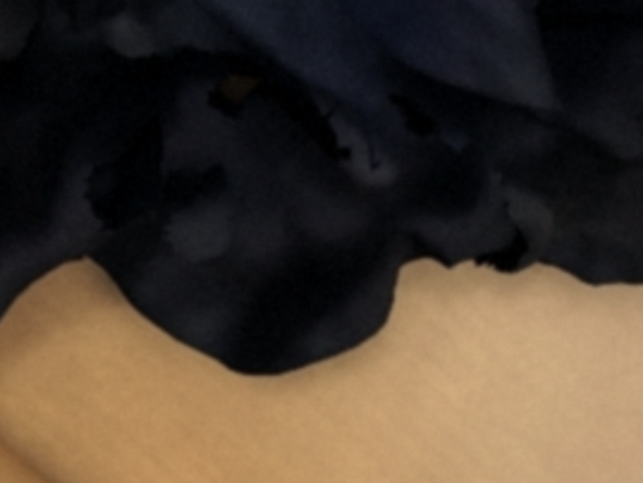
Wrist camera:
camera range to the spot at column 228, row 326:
39.4 centimetres.
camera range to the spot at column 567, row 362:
40.3 centimetres.
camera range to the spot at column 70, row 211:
33.1 centimetres.
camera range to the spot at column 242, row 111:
33.9 centimetres.
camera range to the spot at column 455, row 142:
33.6 centimetres.
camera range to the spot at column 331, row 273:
36.6 centimetres.
